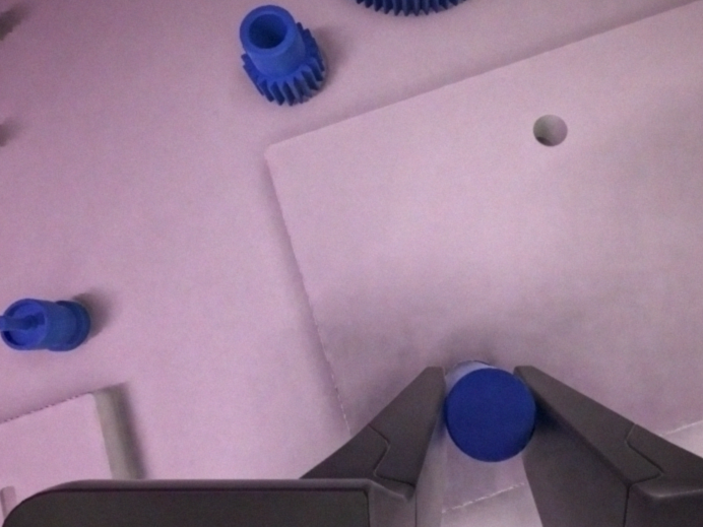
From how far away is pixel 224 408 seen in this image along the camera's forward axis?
0.462ft

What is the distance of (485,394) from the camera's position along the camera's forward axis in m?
0.082

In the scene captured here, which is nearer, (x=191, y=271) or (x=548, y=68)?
(x=548, y=68)

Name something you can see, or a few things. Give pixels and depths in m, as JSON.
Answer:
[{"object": "blue cylinder peg", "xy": [481, 412], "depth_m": 0.081}]

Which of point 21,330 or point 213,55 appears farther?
point 213,55

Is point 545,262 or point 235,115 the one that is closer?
point 545,262

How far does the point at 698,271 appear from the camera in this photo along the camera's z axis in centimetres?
11.2

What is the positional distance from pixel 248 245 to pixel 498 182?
0.075 m

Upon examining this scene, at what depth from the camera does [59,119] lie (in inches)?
6.55

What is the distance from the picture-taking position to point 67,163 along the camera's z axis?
16.3cm

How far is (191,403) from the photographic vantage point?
143 millimetres

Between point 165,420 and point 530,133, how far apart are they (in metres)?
0.129

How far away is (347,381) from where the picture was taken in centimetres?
12.3

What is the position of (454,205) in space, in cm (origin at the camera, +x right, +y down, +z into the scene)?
(2.8, -1.5, 12.6)

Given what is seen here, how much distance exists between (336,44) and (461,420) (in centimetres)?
12.4

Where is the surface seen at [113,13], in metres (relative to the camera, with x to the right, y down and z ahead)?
(-0.076, -0.081, 0.170)

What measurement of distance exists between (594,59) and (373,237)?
7.9 centimetres

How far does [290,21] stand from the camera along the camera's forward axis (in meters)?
0.136
